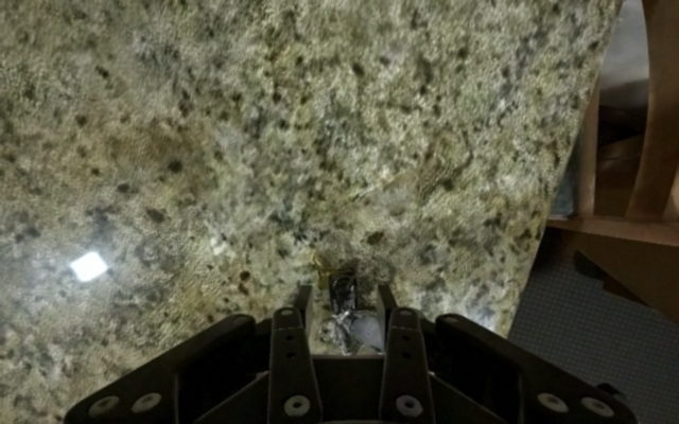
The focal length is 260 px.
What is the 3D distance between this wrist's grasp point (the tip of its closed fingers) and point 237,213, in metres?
0.092

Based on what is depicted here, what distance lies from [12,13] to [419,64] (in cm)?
26.1

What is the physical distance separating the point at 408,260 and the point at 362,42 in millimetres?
148

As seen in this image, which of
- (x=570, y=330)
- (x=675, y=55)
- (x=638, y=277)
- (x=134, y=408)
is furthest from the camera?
(x=570, y=330)

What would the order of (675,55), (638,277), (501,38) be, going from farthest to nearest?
(638,277), (675,55), (501,38)

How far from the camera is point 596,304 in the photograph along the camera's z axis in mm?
1188

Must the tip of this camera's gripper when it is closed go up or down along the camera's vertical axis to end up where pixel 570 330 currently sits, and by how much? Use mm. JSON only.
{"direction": "down", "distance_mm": 488}

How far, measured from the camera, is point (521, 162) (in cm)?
17.8

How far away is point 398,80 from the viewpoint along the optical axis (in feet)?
0.564

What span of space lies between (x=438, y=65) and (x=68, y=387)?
1.123 ft

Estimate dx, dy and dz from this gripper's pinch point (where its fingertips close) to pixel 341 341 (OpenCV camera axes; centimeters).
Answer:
(-0.2, 3.6, 2.3)

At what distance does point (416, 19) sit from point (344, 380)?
203 mm

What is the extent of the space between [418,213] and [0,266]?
289 mm

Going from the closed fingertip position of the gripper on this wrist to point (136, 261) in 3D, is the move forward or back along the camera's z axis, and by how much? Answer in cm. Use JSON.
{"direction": "forward", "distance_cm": 1.9}

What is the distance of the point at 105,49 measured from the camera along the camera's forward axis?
16.8cm

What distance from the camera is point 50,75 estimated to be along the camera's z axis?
0.168 metres

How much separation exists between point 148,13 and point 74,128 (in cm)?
8.9

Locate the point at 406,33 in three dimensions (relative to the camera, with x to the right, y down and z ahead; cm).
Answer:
(4.4, -11.6, 17.0)

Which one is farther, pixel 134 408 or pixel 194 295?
pixel 194 295

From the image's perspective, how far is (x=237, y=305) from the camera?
18.4 centimetres

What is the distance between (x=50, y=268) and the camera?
0.179 metres

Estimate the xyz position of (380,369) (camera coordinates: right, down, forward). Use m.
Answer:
(0.012, 0.047, 0.078)

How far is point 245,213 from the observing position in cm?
17.8

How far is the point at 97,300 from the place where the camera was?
0.596ft

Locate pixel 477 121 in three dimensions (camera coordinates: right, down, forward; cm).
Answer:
(9.3, -6.1, 17.5)

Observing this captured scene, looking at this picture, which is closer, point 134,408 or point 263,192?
point 134,408

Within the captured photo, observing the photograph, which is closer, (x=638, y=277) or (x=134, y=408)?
(x=134, y=408)
